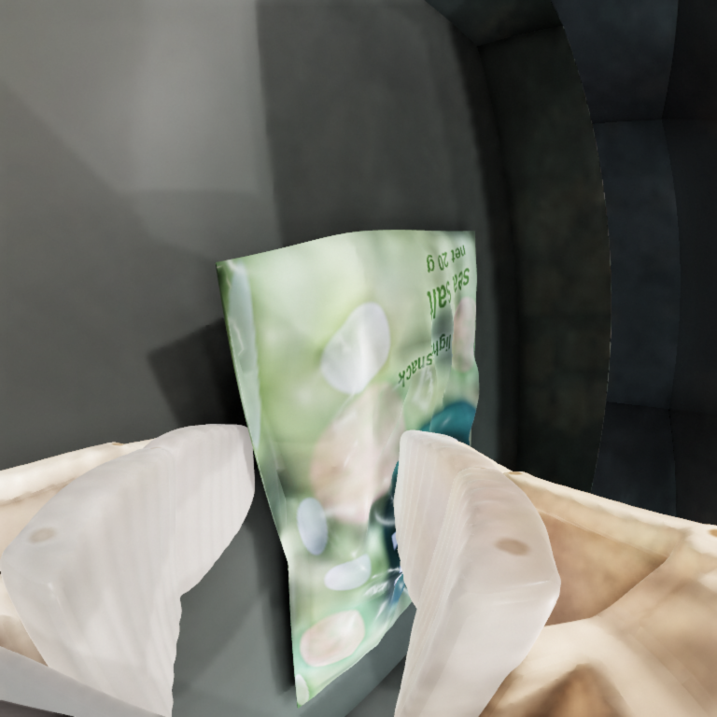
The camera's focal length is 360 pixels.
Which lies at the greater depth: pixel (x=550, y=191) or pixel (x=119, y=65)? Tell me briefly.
Farther: pixel (x=550, y=191)

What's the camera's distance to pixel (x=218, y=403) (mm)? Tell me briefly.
Depth: 106 mm.

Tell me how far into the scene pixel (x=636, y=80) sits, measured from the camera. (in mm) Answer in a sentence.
I'd say 288 mm.

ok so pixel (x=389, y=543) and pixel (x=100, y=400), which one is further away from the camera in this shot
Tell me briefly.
Looks like pixel (x=389, y=543).

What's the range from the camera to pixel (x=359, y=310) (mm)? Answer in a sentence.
The depth is 108 mm.

